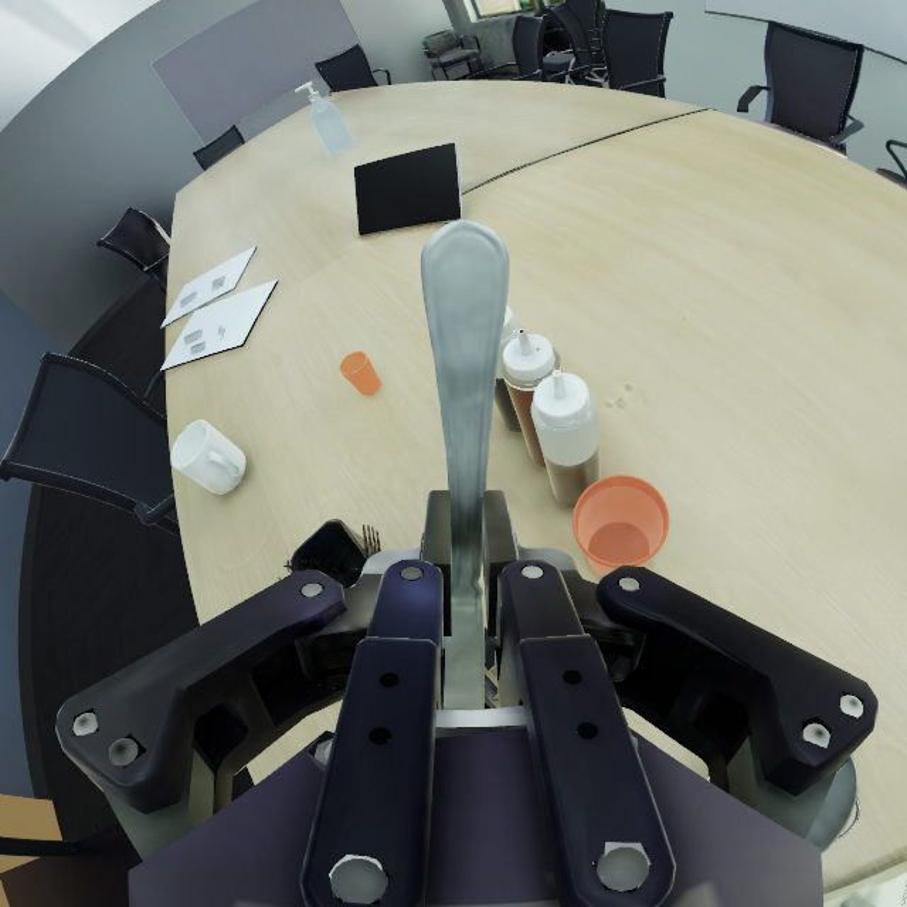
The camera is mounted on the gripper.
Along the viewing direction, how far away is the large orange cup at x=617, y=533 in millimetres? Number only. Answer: 389
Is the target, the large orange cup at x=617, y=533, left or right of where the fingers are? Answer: right
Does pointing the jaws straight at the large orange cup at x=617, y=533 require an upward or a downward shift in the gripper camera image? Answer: down
